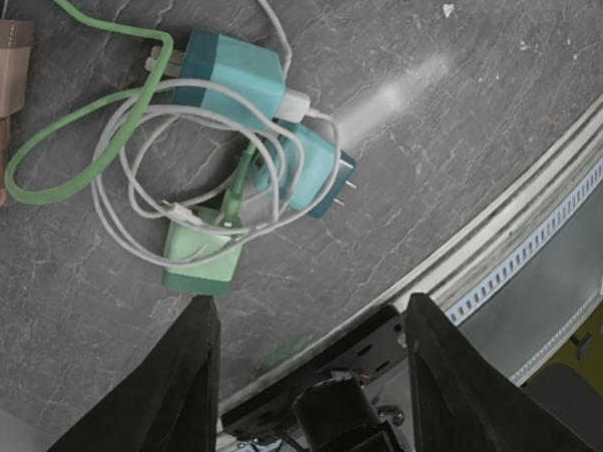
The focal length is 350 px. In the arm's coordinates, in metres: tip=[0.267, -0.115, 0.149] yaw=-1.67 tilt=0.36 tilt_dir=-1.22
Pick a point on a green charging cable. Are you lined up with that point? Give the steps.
Green charging cable: pixel (151, 84)
Spot straight below the gripper: (243, 170)
Gap right in the picture ≈ -0.038 m
Gap up in the picture ≈ 0.062 m
Picture right, in the arm's axes = (cos(yaw), sin(yaw)) = (cos(-1.67), sin(-1.67)) = (-0.099, -0.995)
Picture up, in the arm's axes = (-sin(yaw), cos(yaw)) = (0.995, -0.099)
Move = gap right × picture right + gap up × picture up = -0.038 × (-0.099, -0.995) + 0.062 × (0.995, -0.099) = (0.065, 0.032) m
New position = tip + move = (0.267, -0.115) + (0.065, 0.032) = (0.332, -0.083) m
Distance to move = √(0.065² + 0.032²) = 0.072 m
Lined up (within 0.02 m)? 0.072 ≥ 0.02, so no
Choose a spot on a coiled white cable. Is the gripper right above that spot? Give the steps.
Coiled white cable: pixel (178, 210)
Spot straight below the gripper: (243, 170)
Gap right in the picture ≈ -0.038 m
Gap up in the picture ≈ -0.002 m
Picture right, in the arm's axes = (cos(yaw), sin(yaw)) = (cos(-1.67), sin(-1.67)) = (-0.099, -0.995)
Picture up, in the arm's axes = (-sin(yaw), cos(yaw)) = (0.995, -0.099)
Move = gap right × picture right + gap up × picture up = -0.038 × (-0.099, -0.995) + (-0.002) × (0.995, -0.099) = (0.002, 0.038) m
New position = tip + move = (0.267, -0.115) + (0.002, 0.038) = (0.269, -0.077) m
Distance to move = √(0.002² + 0.038²) = 0.038 m
Lined up (within 0.02 m)? 0.038 ≥ 0.02, so no
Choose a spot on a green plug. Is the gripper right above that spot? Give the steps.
Green plug: pixel (213, 270)
Spot straight below the gripper: (243, 170)
Gap right in the picture ≈ -0.026 m
Gap up in the picture ≈ -0.047 m
Picture right, in the arm's axes = (cos(yaw), sin(yaw)) = (cos(-1.67), sin(-1.67)) = (-0.099, -0.995)
Picture up, in the arm's axes = (-sin(yaw), cos(yaw)) = (0.995, -0.099)
Move = gap right × picture right + gap up × picture up = -0.026 × (-0.099, -0.995) + (-0.047) × (0.995, -0.099) = (-0.044, 0.031) m
New position = tip + move = (0.267, -0.115) + (-0.044, 0.031) = (0.223, -0.084) m
Distance to move = √((-0.044)² + 0.031²) = 0.054 m
Lined up (within 0.02 m)? 0.054 ≥ 0.02, so no
